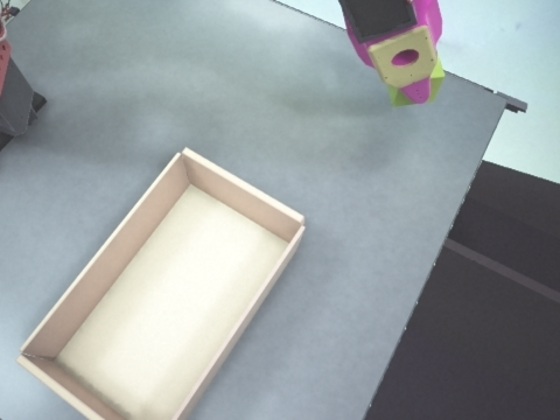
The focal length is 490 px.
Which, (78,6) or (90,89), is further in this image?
(78,6)

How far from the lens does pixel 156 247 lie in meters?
0.353

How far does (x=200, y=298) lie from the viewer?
13.39 inches

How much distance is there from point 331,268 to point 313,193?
6.1 centimetres

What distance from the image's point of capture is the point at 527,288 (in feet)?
2.283

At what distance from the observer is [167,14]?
442 mm

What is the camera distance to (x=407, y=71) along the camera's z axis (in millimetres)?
284

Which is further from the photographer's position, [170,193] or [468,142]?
[468,142]

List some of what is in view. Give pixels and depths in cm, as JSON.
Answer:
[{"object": "open-top box", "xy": [172, 260], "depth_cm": 34.9}]

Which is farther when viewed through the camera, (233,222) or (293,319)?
(233,222)

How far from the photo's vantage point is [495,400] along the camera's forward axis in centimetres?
104.0

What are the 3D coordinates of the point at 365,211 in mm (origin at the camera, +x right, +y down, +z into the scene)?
(64, 1, 375)

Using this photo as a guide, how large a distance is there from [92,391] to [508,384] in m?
0.978

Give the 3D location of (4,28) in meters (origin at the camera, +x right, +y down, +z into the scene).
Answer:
(-0.174, -0.115, 0.299)

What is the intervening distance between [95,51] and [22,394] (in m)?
0.283

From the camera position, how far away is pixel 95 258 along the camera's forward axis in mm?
299

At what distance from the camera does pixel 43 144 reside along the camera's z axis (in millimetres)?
385

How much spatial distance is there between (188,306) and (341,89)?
21.8cm
